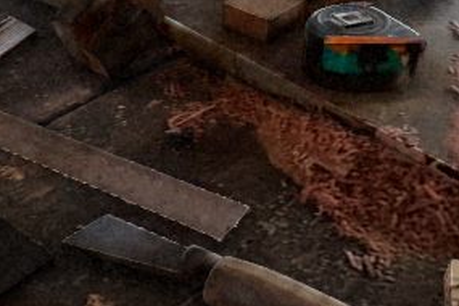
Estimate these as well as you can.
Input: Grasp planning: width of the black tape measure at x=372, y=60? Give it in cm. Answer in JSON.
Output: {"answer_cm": 9.0}
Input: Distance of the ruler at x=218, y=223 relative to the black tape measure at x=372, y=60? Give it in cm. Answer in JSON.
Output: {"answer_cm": 17.7}
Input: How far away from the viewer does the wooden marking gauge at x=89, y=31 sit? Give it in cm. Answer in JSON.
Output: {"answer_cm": 57.1}
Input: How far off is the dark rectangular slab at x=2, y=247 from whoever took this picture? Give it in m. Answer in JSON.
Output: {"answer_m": 0.433}
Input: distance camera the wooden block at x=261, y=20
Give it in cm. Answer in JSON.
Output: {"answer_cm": 57.0}
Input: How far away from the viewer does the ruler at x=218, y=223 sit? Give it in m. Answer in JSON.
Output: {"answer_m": 0.447}
